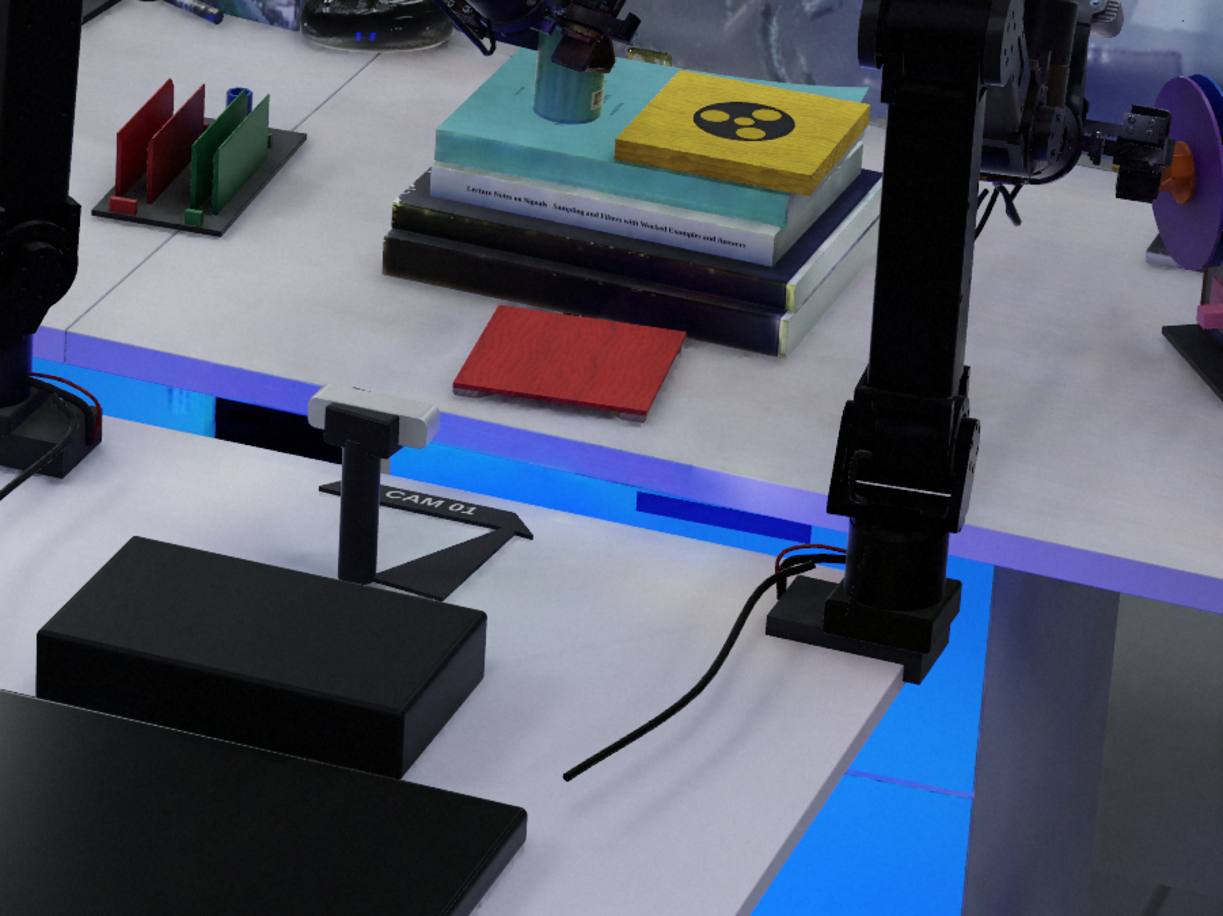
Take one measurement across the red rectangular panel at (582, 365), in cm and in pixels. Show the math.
True size: about 13.1 cm
Endpoints: (472, 349), (665, 377)
Apparent size = sqrt((665 - 472)^2 + (377 - 349)^2) = 195 px
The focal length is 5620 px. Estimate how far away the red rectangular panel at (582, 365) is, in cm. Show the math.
Distance from the camera = focal length * true size / apparent size = 5620 * 13.1 / 195 = 377.5 cm
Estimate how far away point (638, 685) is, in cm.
333.9
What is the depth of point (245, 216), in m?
3.940
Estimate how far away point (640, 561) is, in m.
3.488
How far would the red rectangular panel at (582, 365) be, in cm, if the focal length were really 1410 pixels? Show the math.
Distance from the camera = focal length * true size / apparent size = 1410 * 13.1 / 195 = 94.7 cm
